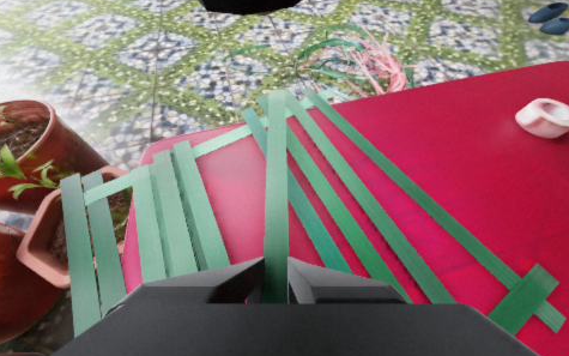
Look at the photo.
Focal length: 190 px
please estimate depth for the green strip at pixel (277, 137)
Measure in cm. 15.9
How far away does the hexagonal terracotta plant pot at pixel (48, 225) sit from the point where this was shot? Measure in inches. 18.8
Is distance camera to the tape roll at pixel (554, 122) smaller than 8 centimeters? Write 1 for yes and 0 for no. 0
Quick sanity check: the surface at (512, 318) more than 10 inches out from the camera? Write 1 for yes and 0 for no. 0
